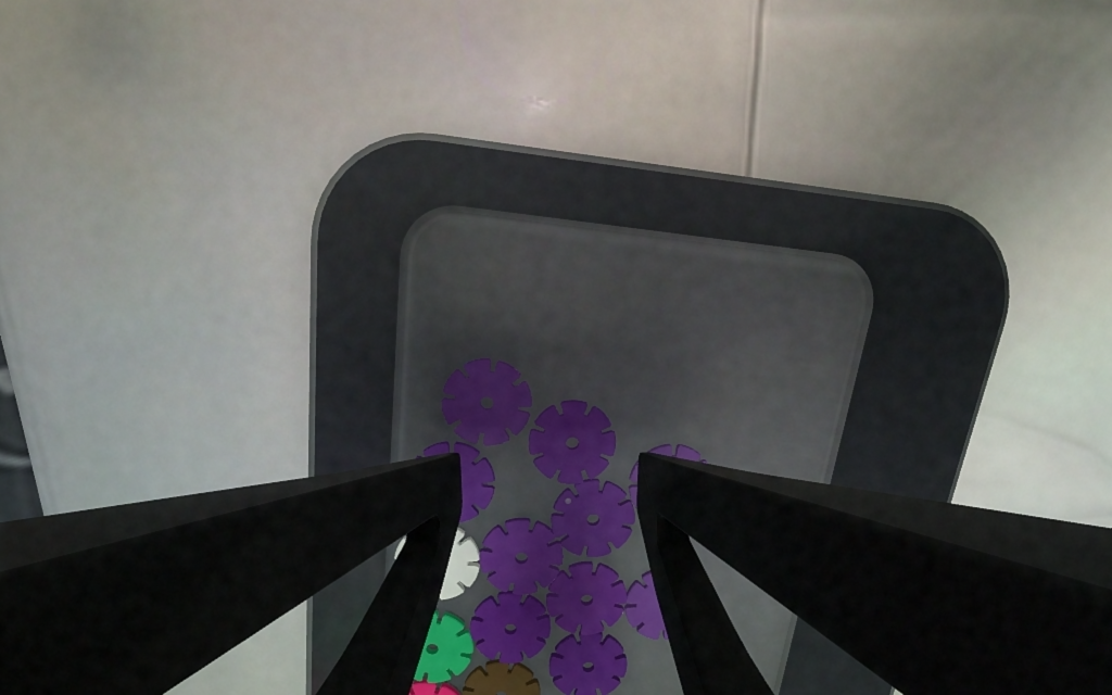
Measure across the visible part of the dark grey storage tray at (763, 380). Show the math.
Real size ~ 19.1 cm
Edges: (309, 322), (977, 414)
Size in pixels = sqrt((977 - 309)**2 + (414 - 322)**2) = 674 px
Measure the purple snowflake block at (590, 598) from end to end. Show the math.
Real size ~ 3.2 cm
Edges: (546, 598), (626, 598)
Size in pixels = 626 - 546 = 80 px
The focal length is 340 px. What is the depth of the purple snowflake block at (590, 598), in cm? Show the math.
Distance = focal length * real size / size in pixels = 340 * 3.2 / 80 = 13.6 cm
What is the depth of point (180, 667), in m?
0.021
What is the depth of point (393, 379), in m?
0.119
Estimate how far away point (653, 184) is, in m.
0.088
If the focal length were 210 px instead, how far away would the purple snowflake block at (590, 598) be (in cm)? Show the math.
Distance = focal length * real size / size in pixels = 210 * 3.2 / 80 = 8.4 cm
